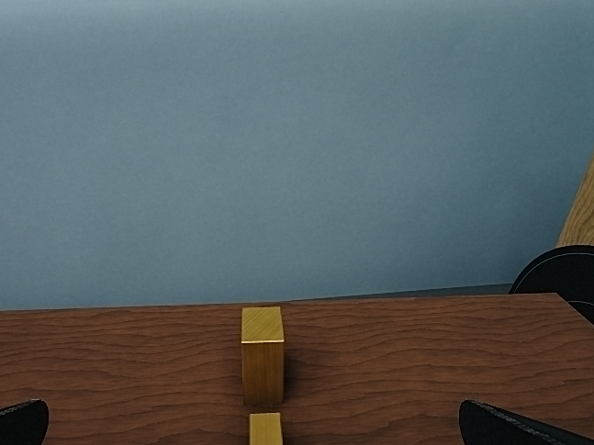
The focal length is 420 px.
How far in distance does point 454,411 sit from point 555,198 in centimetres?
48.8

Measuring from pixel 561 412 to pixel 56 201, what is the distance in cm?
48.9

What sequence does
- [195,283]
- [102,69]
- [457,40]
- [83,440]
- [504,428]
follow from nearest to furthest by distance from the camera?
[504,428] < [83,440] < [102,69] < [457,40] < [195,283]

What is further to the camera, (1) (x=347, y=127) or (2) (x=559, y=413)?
(1) (x=347, y=127)

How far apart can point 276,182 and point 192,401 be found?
14.58 inches

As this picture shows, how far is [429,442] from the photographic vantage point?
119mm

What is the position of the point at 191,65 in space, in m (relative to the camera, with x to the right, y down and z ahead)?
(-0.110, -0.164, 0.432)

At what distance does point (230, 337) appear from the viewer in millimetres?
154

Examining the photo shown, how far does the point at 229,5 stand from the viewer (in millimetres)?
422

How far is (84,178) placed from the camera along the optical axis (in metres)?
0.458

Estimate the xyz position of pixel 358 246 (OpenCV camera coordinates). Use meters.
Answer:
(0.074, 0.029, 0.528)

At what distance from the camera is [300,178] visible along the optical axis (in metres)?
0.486

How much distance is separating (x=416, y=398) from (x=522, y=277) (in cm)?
20.3

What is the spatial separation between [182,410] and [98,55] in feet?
1.340

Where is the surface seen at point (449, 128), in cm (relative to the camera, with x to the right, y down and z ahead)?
(16.9, -10.5, 48.4)

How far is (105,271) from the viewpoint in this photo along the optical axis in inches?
19.79

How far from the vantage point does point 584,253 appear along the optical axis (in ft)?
0.801

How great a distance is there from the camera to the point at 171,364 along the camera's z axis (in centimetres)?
14.1

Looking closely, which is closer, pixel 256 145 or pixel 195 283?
pixel 256 145

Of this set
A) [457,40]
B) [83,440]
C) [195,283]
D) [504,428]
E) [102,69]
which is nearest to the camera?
[504,428]

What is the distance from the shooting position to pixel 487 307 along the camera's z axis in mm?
176

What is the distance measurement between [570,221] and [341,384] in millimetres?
336
